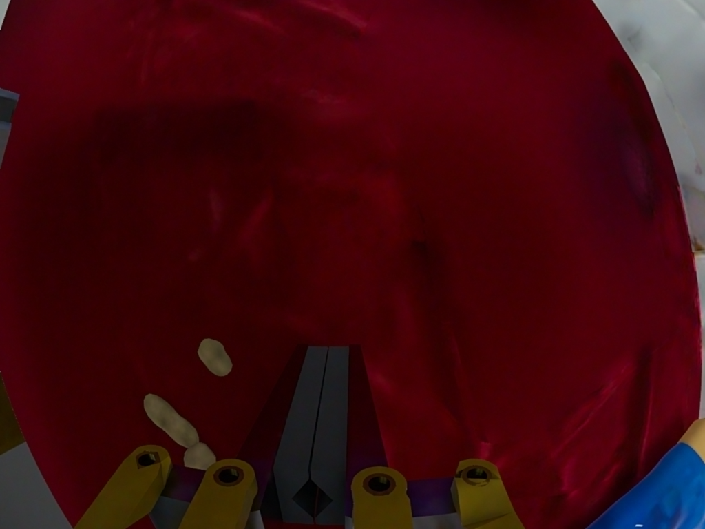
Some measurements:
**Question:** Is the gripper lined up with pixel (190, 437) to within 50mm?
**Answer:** No.

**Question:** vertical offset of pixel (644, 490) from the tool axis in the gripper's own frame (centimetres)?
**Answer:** 14.4cm down.

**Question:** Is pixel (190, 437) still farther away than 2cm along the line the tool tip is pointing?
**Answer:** Yes.

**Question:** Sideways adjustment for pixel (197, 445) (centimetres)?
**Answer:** 8.8cm left.

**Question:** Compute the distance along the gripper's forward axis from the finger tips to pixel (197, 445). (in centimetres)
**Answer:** Roughly 3.8cm.

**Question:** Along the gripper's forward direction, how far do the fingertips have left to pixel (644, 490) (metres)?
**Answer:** Roughly 0.008m.

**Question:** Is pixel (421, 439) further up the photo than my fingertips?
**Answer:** No.

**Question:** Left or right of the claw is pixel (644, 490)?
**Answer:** Right.

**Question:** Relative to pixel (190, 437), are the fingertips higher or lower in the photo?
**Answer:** Higher.

